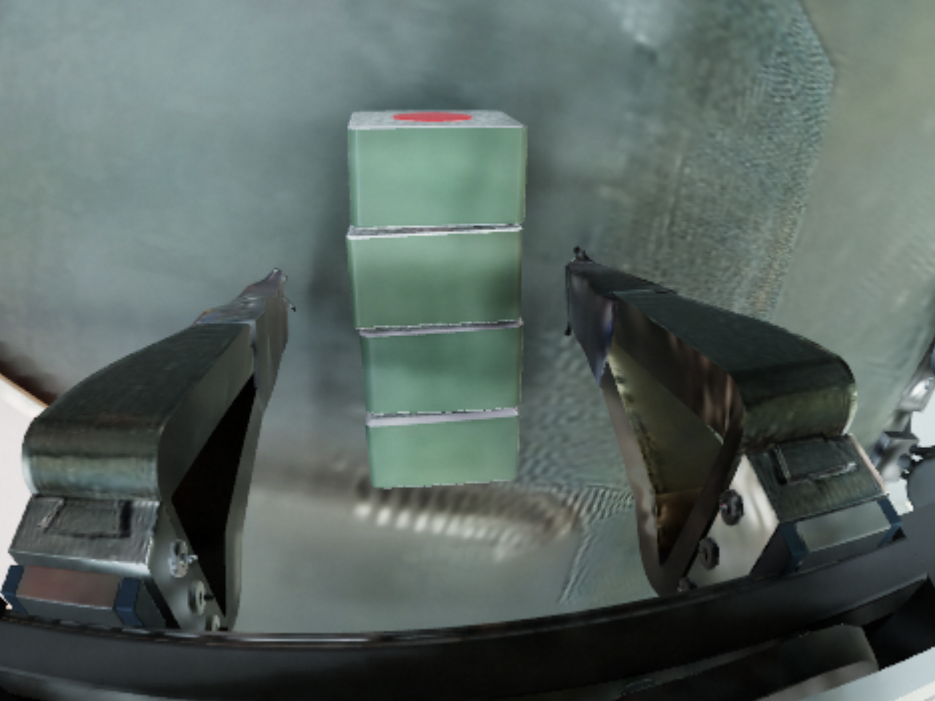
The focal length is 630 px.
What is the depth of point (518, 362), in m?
0.14
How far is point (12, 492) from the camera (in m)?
0.20
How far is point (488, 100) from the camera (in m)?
0.16
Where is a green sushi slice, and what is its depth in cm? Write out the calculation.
Pixel: (480, 370)
Endpoints: (361, 373), (521, 363)
Size in the image = sqrt((521 - 361)^2 + (373 - 363)^2) = 160 px
Real size ≈ 3.7 cm
Distance = focal length * real size / size in the image = 630 * 3.7 / 160 = 14.6 cm
